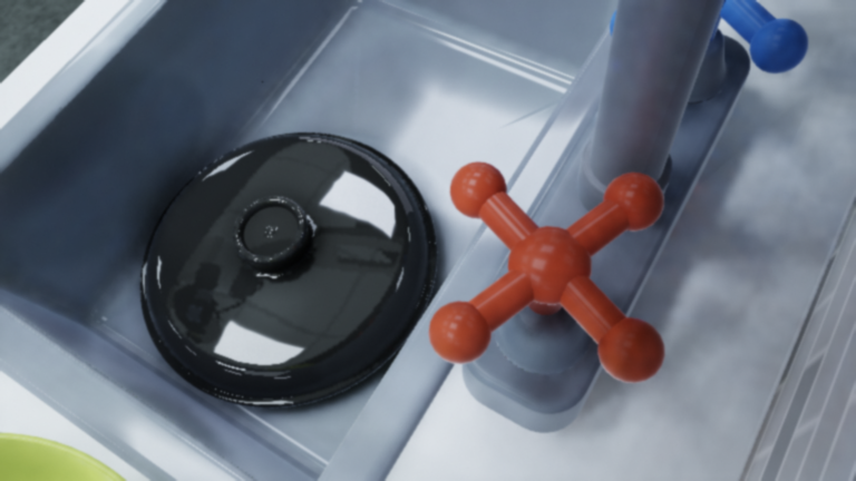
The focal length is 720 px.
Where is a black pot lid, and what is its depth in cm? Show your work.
Pixel: (283, 245)
Edges: (181, 377), (395, 163)
Apparent size = √((395 - 181)² + (377 - 163)²) = 303 px
Actual size ≈ 12.1 cm
Depth = focal length × actual size / apparent size = 720 × 12.1 / 303 = 28.8 cm
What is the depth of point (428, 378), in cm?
20.0
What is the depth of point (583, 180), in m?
0.191
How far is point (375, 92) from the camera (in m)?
0.343
